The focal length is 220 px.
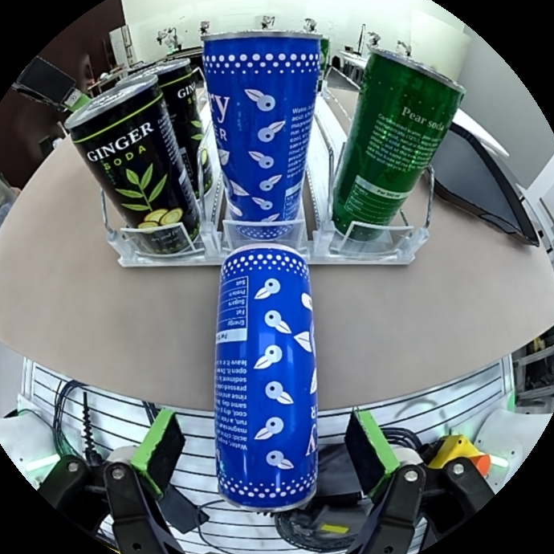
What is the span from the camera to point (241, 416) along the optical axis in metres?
0.076

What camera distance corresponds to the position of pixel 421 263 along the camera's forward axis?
170mm

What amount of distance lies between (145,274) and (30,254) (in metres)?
0.227

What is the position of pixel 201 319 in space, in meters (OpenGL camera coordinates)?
(-0.052, -0.030, -0.143)

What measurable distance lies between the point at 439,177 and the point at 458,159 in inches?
5.63

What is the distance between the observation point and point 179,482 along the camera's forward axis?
0.180m

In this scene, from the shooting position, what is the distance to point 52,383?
21.0cm

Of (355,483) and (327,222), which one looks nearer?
(327,222)

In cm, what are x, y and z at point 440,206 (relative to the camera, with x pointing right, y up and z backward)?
(20.2, 8.5, -20.8)

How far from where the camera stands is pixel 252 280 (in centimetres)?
10.1

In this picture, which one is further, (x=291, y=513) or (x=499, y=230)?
(x=499, y=230)

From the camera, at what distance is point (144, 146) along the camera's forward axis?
74 millimetres

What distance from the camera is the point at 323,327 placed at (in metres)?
0.145

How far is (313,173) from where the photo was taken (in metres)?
0.197

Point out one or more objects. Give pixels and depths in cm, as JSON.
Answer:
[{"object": "green soda can", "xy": [379, 146], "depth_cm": 8.8}, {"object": "blue water can", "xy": [256, 300], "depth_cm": 9.6}, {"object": "black serving tray", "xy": [469, 165], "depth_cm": 27.2}, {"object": "black soda can", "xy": [120, 136], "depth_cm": 6.2}]

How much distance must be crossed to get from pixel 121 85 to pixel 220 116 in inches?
2.85

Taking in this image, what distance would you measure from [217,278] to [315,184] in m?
0.123

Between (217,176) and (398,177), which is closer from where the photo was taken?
(398,177)
